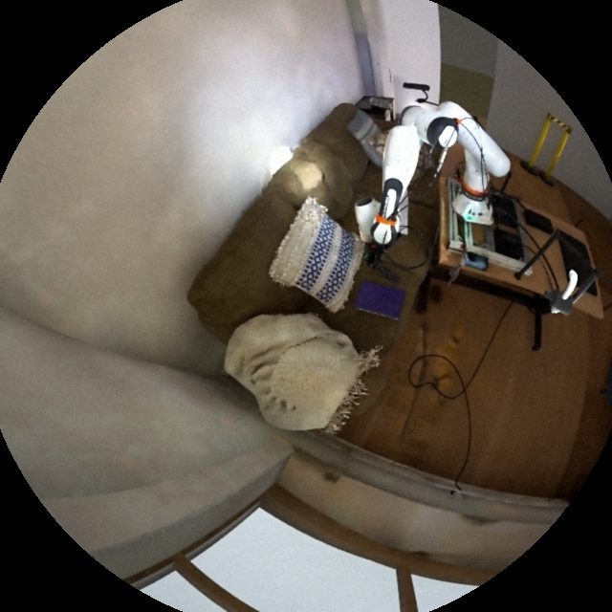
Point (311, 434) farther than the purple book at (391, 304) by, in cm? Point (311, 434) is farther from the camera than the purple book at (391, 304) by 15.9cm.
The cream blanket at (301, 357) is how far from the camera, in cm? Along the camera's viewing axis, the cream blanket at (301, 357) is 82.4cm out.
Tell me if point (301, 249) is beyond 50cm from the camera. Yep
